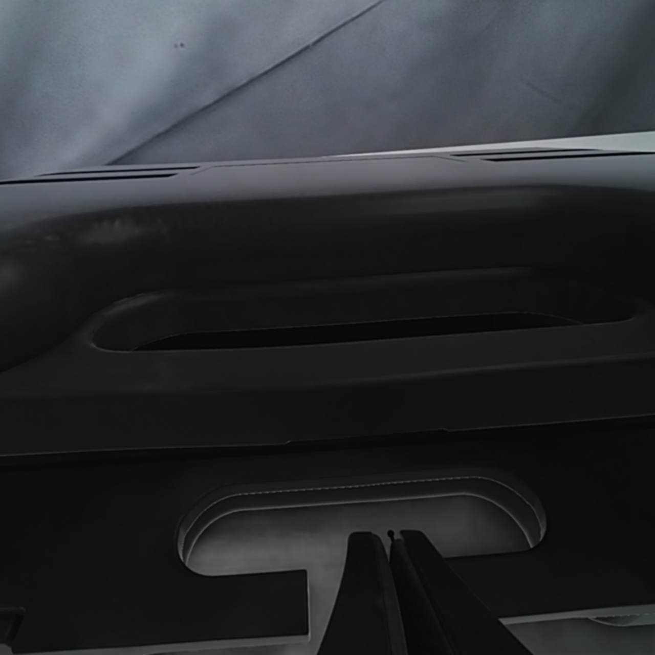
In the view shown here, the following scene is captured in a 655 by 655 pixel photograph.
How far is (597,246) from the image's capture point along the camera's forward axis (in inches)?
3.25

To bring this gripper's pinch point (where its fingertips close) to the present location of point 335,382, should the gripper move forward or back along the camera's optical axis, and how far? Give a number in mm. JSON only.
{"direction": "back", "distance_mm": 29}

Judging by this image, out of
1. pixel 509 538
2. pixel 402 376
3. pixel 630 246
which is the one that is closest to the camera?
pixel 402 376

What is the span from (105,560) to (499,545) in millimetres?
110

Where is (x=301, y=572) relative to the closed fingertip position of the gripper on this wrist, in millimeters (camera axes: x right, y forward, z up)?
(-17, 15, -9)

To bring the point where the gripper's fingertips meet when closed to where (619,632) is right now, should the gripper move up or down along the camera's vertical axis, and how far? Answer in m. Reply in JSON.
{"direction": "down", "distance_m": 0.032}

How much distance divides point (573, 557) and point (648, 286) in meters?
0.07

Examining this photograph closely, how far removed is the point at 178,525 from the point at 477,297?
92 mm

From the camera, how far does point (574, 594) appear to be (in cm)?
9.4

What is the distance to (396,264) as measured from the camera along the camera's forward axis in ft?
0.29

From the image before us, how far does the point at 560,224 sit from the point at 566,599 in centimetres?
8.1

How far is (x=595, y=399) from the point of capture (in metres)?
0.06

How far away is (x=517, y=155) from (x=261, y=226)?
0.12 metres

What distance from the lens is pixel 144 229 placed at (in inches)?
3.28

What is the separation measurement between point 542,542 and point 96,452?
4.86 inches

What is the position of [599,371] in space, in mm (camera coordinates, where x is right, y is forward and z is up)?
(36, 56, -6)

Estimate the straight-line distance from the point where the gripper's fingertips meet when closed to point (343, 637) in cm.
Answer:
3.5

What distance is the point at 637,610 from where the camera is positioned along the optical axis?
95 millimetres

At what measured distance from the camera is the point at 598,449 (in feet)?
0.40

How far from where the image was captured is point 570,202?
0.09m

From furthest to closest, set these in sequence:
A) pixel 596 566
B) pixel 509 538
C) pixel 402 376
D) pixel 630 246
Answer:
pixel 509 538 > pixel 596 566 > pixel 630 246 > pixel 402 376

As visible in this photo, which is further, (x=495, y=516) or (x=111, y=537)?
(x=495, y=516)

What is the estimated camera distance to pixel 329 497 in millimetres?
129

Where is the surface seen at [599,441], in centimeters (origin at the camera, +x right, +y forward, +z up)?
(8.0, 12.3, -3.3)

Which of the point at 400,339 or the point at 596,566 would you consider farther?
the point at 596,566

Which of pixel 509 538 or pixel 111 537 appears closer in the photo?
pixel 111 537

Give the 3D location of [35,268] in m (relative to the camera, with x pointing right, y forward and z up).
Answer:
(-0.044, 0.063, 0.009)
